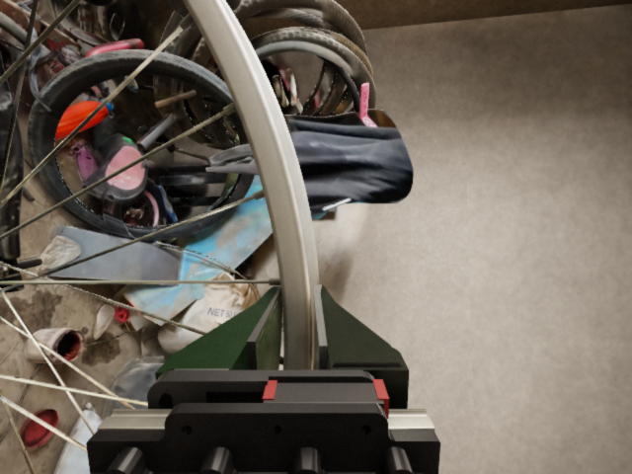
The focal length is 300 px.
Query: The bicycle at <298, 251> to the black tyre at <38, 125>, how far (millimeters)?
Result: 1019
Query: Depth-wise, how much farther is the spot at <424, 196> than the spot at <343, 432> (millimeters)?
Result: 1399
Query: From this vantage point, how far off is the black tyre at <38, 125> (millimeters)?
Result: 787
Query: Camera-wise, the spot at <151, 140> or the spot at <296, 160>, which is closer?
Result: spot at <296, 160>
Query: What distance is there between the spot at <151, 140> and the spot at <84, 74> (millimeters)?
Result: 209
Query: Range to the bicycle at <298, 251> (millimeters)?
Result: 139
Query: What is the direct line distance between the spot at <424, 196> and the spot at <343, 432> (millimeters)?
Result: 1515
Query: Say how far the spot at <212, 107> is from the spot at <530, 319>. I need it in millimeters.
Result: 1658
